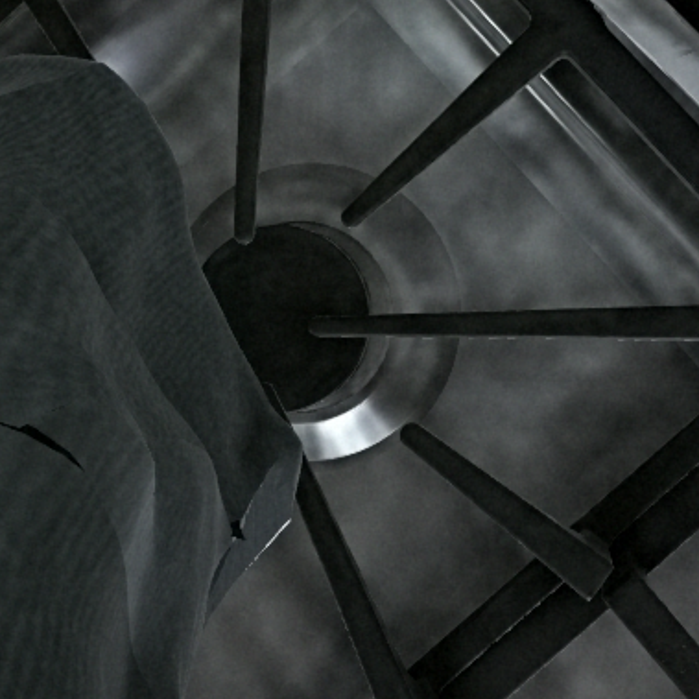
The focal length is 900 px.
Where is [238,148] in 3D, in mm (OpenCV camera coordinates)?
(-34, -63, 282)

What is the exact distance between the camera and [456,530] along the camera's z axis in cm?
34.7

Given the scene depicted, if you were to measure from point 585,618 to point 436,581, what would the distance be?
0.232ft

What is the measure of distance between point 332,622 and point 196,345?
21.2 centimetres

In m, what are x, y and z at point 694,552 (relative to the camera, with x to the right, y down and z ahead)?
(0.125, 0.073, 0.327)

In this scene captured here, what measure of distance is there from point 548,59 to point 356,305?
10.4 centimetres

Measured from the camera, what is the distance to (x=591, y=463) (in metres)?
0.334

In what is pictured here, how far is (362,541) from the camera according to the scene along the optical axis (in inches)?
13.99

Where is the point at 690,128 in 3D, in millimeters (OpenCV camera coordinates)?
(100, -64, 248)

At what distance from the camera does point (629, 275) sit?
0.326 metres

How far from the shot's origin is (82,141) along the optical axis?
0.506ft

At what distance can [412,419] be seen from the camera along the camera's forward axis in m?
0.348

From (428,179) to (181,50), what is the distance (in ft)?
0.360

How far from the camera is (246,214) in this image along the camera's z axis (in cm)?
28.2

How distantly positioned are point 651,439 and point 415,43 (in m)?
0.175

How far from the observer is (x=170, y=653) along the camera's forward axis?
0.137 metres

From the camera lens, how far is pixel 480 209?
337 mm
